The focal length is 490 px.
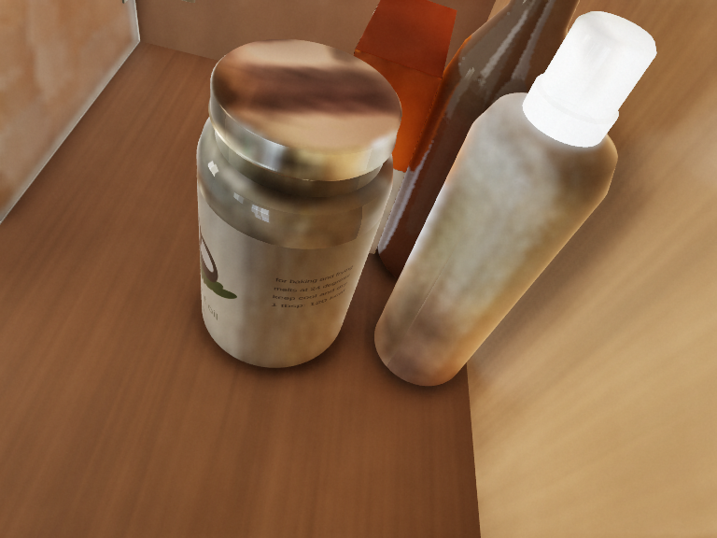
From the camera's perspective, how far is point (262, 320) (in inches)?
8.82

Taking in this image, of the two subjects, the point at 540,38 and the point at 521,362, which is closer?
the point at 540,38

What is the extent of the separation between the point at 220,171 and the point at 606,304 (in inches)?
5.83

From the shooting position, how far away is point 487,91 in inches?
8.55

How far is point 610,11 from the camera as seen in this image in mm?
213

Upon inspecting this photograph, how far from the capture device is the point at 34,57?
0.285 meters

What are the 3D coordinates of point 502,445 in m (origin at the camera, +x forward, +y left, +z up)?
(0.230, -0.068, -0.084)

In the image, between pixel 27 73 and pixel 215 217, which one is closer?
pixel 215 217

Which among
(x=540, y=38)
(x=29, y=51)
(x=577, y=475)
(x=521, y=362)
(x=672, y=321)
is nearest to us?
(x=672, y=321)

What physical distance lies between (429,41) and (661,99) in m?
0.124

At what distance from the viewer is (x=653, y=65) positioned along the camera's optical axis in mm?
176

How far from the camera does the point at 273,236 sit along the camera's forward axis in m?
0.181

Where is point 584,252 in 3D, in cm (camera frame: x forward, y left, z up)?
(19.5, -9.1, 0.7)

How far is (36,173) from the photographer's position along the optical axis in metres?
0.312

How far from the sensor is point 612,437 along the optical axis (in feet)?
0.523

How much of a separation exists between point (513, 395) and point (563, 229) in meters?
0.091

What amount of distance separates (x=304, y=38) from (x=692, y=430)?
0.396 meters
